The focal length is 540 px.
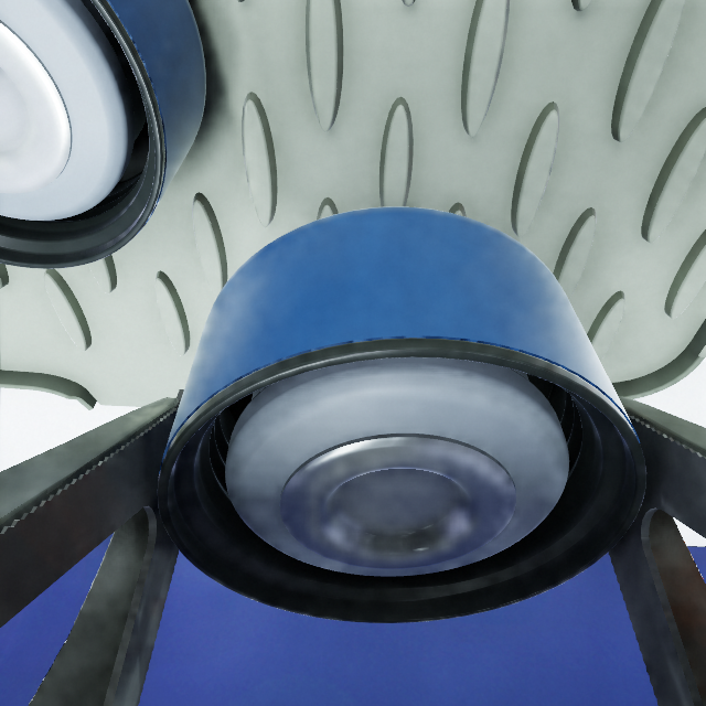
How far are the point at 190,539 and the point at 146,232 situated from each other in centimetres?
9.4

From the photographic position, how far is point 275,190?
0.437 feet

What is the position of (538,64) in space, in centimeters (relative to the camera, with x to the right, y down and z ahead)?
(3.8, -5.9, 11.0)

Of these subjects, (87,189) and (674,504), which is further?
(87,189)

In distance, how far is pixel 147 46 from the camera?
8.3cm

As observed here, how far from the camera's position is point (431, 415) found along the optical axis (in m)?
0.06

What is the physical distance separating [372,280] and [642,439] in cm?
4.3

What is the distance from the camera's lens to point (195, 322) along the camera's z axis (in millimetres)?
168

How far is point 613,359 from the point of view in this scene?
169mm

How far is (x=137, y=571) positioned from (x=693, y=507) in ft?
0.23

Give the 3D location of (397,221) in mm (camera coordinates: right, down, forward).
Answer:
(6, -17, 72)

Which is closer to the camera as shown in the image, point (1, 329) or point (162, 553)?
point (162, 553)

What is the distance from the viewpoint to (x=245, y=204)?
0.451 ft

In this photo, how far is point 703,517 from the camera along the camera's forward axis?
0.06 metres

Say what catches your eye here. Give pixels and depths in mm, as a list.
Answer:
- blue lid (380, 366): 63 mm

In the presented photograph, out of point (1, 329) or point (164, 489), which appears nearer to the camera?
point (164, 489)

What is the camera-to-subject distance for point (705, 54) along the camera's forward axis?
0.352ft

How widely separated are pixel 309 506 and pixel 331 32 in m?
0.09
